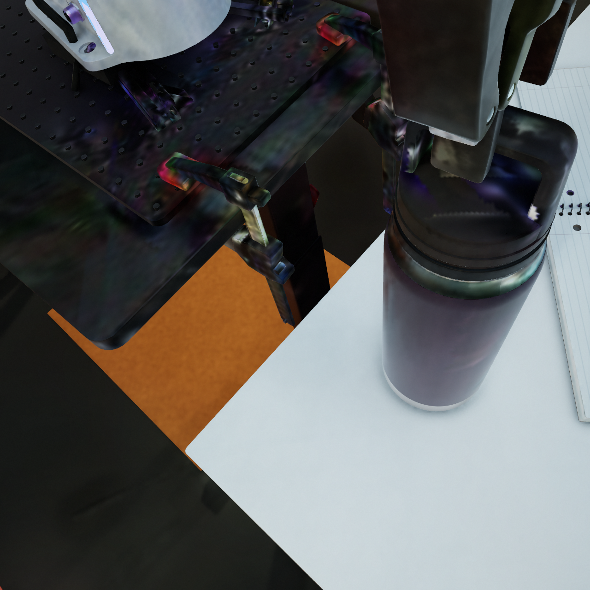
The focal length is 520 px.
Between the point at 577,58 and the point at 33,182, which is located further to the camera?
the point at 577,58

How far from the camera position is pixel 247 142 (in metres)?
0.464

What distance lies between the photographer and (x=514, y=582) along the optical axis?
36.9 centimetres

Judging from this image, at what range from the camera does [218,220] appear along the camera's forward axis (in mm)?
431

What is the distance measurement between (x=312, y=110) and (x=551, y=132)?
304 mm

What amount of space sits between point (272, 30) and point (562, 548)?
1.716 feet

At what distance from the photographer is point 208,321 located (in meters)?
1.337

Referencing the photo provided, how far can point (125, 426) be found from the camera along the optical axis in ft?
4.051

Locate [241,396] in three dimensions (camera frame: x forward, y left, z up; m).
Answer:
(0.464, 0.048, -0.090)

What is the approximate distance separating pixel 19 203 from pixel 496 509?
478mm

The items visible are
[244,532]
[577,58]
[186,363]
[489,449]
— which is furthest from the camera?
[186,363]

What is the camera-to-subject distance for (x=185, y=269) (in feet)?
1.370

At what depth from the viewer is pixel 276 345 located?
1.280 metres

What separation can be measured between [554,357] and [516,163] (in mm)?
261

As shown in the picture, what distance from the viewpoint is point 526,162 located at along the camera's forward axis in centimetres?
20.5

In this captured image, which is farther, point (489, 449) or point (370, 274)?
point (370, 274)

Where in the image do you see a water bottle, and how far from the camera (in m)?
(437, 365), 0.341 m

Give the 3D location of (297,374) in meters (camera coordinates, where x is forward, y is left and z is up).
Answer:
(0.467, -0.002, -0.071)
